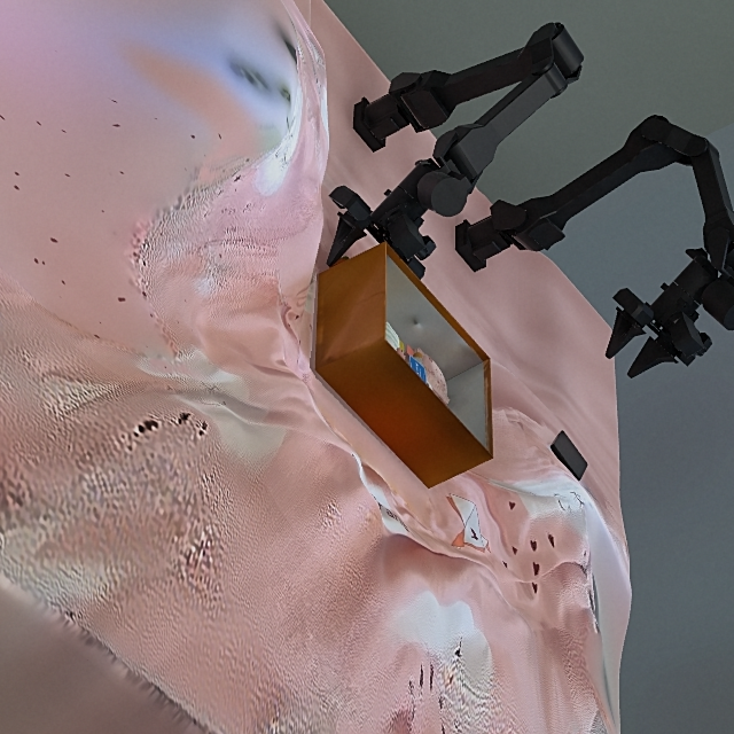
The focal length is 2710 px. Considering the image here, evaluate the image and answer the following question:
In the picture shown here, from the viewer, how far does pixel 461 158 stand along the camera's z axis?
3.98 m

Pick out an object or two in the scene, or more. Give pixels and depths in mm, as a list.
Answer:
- orange open box (406, 428): 3897 mm
- pink duvet (591, 593): 4137 mm

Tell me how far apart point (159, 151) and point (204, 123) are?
0.267 feet

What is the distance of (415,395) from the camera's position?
384.8cm

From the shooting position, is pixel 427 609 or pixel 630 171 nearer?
pixel 427 609

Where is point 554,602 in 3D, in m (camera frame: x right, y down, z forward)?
(0.281, 0.353, 4.057)

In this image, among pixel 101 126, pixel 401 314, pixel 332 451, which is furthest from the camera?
pixel 401 314

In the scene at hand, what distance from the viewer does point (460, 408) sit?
405.0cm

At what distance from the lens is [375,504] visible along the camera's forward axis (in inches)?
144.90

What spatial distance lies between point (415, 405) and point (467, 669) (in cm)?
38.3

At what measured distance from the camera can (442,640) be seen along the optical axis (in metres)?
3.74

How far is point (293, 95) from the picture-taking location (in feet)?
12.02

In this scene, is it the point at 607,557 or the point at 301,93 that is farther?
the point at 607,557

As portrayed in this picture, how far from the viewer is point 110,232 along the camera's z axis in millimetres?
3395

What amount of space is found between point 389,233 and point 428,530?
43.9cm

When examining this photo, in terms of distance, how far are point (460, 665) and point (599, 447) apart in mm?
893

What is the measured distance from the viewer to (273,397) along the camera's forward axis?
11.740 feet

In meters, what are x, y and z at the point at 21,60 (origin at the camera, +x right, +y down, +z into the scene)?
(-0.431, -0.382, 3.380)
